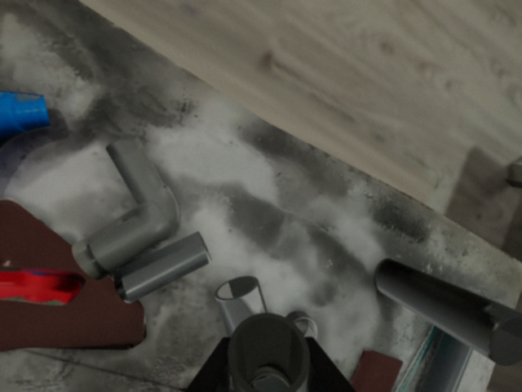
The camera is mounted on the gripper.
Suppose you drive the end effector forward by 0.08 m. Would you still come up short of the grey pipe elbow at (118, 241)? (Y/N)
N.

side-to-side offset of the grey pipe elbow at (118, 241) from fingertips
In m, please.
left by 0.087

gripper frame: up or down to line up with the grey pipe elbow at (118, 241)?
up

